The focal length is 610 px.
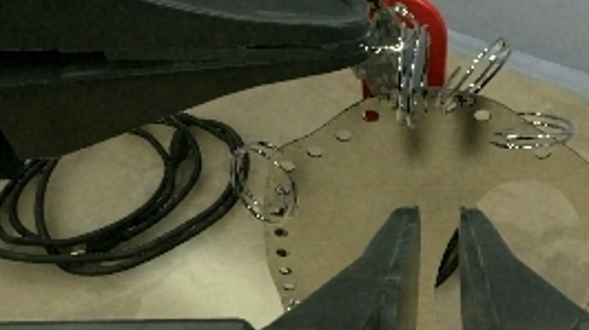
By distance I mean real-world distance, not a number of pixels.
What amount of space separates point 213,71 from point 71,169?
1.621ft

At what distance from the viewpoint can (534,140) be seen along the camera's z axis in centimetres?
13.8

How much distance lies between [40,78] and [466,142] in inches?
3.60

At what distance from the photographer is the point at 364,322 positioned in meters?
0.08

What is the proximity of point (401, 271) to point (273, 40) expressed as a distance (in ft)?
0.17

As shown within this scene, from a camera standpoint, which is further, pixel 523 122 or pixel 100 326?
pixel 523 122

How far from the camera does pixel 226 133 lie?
1.935 feet

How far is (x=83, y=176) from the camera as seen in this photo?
58.6 centimetres

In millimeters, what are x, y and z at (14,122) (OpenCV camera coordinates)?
(-56, -10, 144)

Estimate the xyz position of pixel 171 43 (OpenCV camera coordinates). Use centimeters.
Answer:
(-2.3, -2.4, 12.6)

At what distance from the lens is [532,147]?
133mm

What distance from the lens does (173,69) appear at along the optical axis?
0.430 ft

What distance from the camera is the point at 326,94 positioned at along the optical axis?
0.60 m

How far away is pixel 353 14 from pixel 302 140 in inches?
1.59

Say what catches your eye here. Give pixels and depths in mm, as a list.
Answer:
- metal key holder plate [373,176]: 158 mm
- coiled black cable [140,222]: 522 mm

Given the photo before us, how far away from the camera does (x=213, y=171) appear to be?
56.0cm
